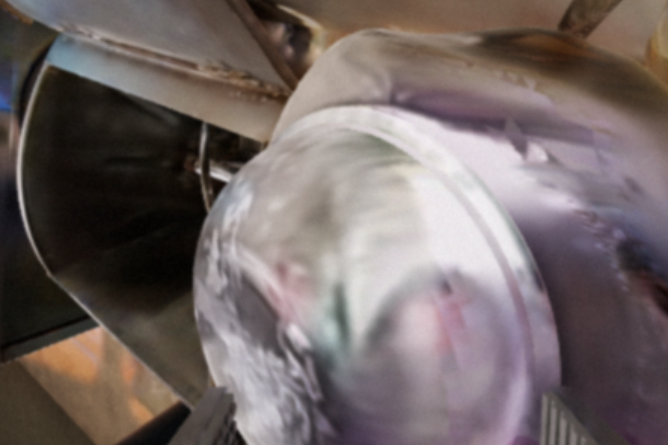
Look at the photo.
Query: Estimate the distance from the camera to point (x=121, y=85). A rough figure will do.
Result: The camera is 16 inches from point (x=121, y=85).
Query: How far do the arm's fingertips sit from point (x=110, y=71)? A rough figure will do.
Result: That's about 17 inches.
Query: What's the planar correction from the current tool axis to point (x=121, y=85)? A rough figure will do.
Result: The alignment correction needed for point (x=121, y=85) in the gripper frame is 10 inches to the left and 6 inches up.
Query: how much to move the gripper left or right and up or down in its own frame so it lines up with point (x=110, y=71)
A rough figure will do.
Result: It's 11 inches to the left and 6 inches up in the gripper's frame.
